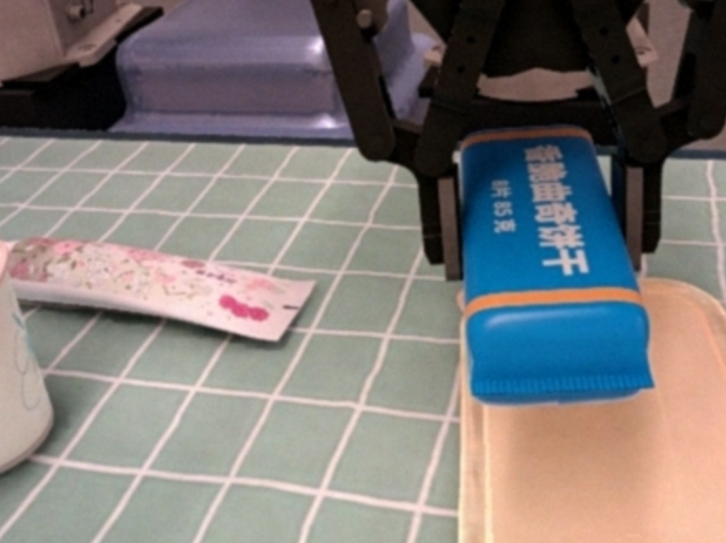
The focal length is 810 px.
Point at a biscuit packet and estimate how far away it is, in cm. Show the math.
Location: (530, 253)
Opposite edges: (463, 271), (630, 260)
Size in the image = sqrt((630 - 463)**2 + (271 - 260)**2) = 167 px
Real size ~ 5.1 cm
Depth = focal length * real size / size in the image = 810 * 5.1 / 167 = 24.7 cm
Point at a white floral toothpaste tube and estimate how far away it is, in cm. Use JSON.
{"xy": [137, 276], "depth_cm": 40.6}
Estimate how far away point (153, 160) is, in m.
0.57
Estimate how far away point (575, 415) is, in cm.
33.6
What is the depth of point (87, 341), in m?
0.41
